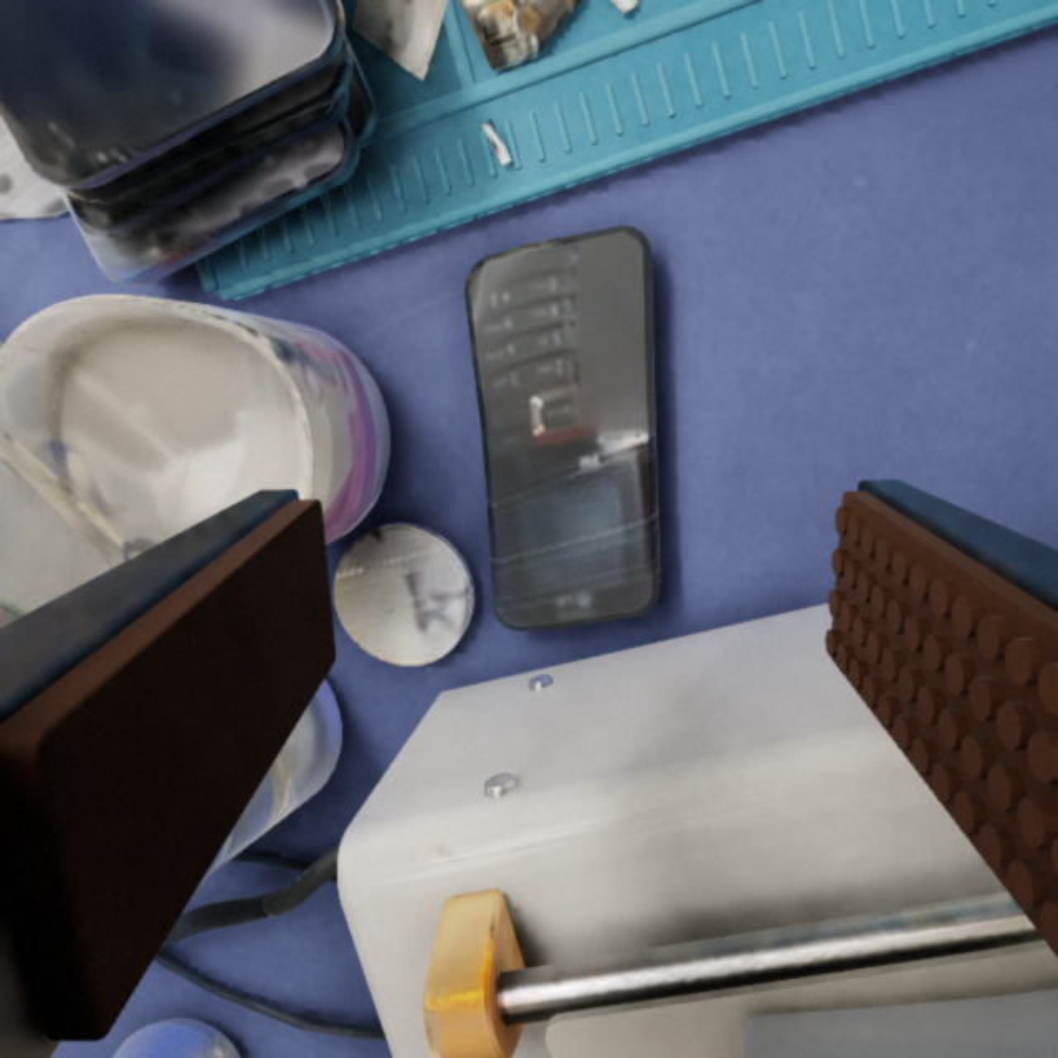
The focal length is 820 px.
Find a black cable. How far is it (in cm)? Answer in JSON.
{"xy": [316, 876], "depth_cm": 22.1}
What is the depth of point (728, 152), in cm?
21.7
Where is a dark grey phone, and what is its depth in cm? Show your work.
Pixel: (592, 544)
Opposite edges: (555, 238), (589, 623)
Size in pixels = sqrt((589 - 555)^2 + (623 - 238)^2) = 386 px
Actual size ≈ 10.4 cm
Distance from the camera = focal length * actual size / size in pixels = 820 * 10.4 / 386 = 22.1 cm
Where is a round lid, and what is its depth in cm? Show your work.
Pixel: (415, 620)
Opposite edges: (353, 543), (455, 644)
Size in pixels = sqrt((455 - 353)^2 + (644 - 543)^2) = 144 px
Actual size ≈ 4.3 cm
Distance from the camera = focal length * actual size / size in pixels = 820 * 4.3 / 144 = 24.5 cm
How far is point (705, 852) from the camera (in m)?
0.147
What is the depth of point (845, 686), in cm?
16.7
